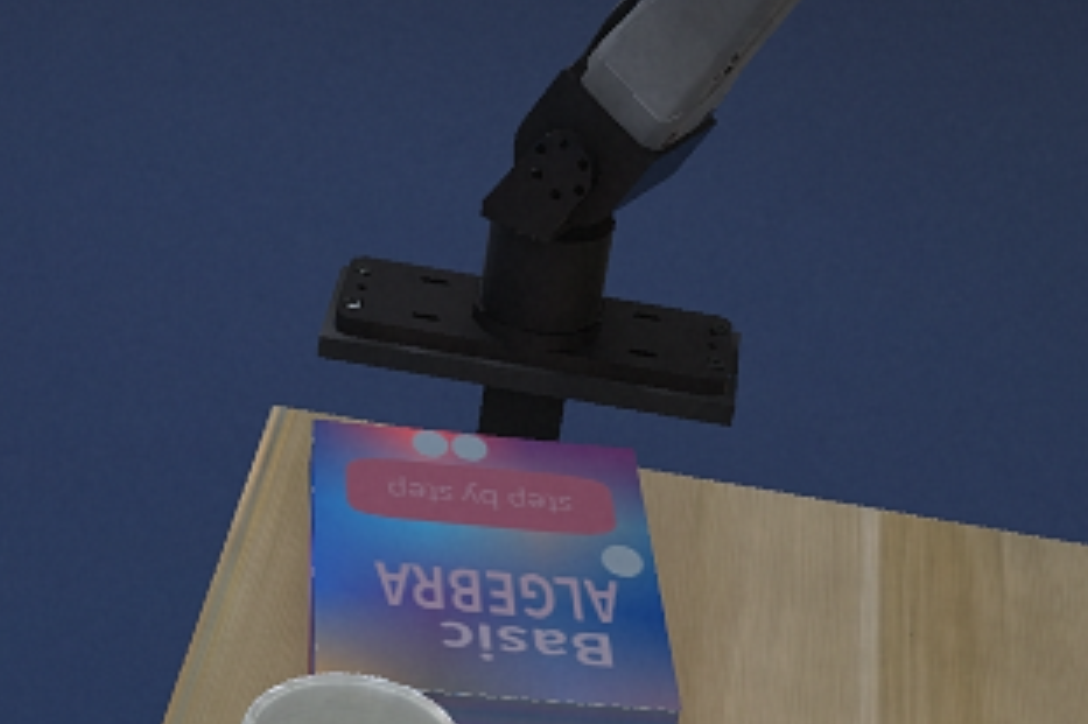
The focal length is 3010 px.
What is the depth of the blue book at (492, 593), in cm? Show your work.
Physical size: about 15.3 cm
Edges: (308, 580), (664, 606)
Size in the image = sqrt((664 - 308)^2 + (606 - 580)^2) = 357 px
Distance from the camera = focal length * physical size / size in the image = 3010 * 15.3 / 357 = 129.0 cm
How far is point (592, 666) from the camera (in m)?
1.251
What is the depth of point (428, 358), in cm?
149.7
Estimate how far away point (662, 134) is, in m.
1.410
